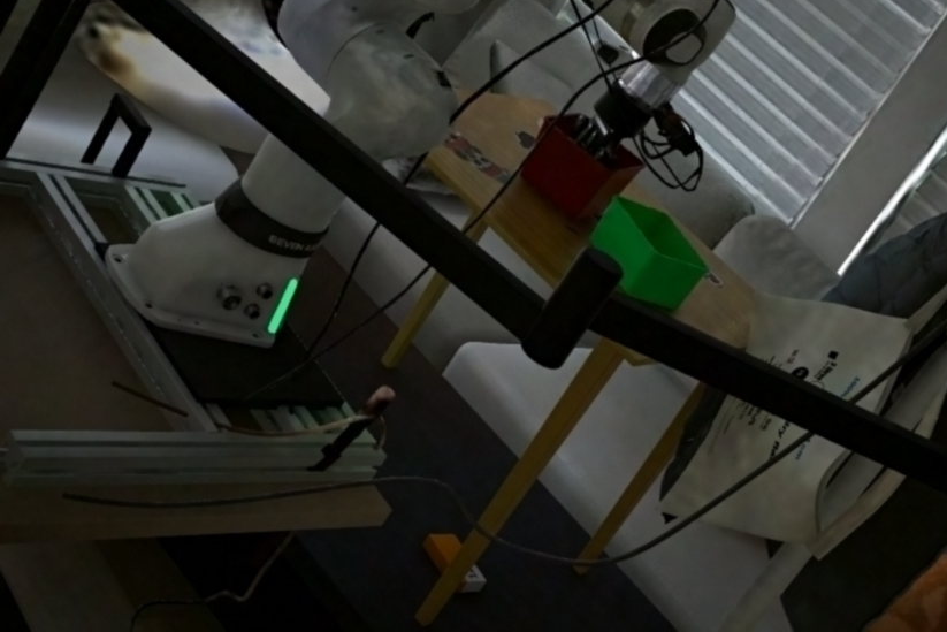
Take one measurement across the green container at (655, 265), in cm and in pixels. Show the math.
Real span: about 16.4 cm
Opposite edges: (609, 205), (683, 301)
Span in the image = sqrt((683 - 609)^2 + (301 - 205)^2) = 121 px
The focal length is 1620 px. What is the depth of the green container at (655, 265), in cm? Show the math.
Depth = focal length * real span / span in the image = 1620 * 16.4 / 121 = 219.6 cm
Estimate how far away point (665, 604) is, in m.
2.681
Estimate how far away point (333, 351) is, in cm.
270.2
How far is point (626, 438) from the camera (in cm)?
302.8
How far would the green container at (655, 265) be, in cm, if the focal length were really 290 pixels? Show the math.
Depth = focal length * real span / span in the image = 290 * 16.4 / 121 = 39.3 cm
